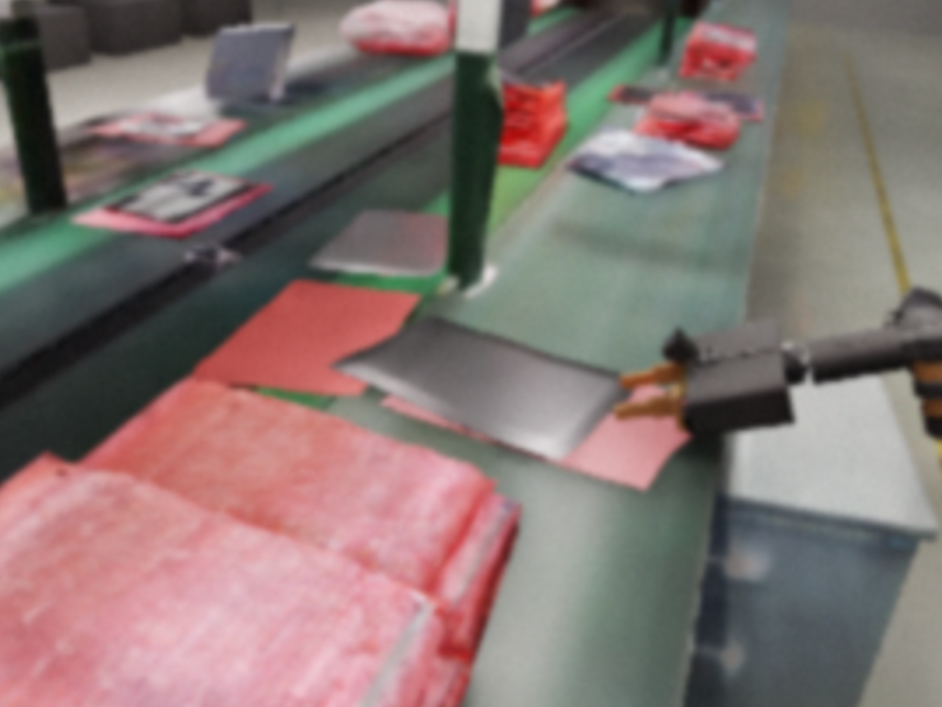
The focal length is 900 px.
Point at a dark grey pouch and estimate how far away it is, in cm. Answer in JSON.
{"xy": [456, 376], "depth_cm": 97.0}
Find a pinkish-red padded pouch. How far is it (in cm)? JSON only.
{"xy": [103, 631], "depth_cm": 46.7}
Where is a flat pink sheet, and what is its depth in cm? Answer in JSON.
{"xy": [611, 446], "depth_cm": 87.2}
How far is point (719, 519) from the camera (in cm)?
107.3
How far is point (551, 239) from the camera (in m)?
1.398
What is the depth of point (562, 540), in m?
0.753
